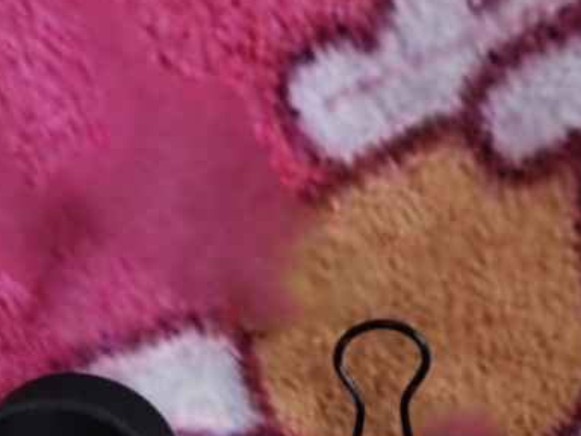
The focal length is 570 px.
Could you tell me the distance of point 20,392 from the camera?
0.093 m

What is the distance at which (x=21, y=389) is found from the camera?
9.4 cm

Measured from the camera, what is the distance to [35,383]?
9.4 cm

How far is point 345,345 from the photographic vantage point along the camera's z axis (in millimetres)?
88

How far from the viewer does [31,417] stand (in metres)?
0.098

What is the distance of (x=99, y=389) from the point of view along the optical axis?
9.2 centimetres

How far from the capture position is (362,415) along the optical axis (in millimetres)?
90

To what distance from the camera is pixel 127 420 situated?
0.294 ft
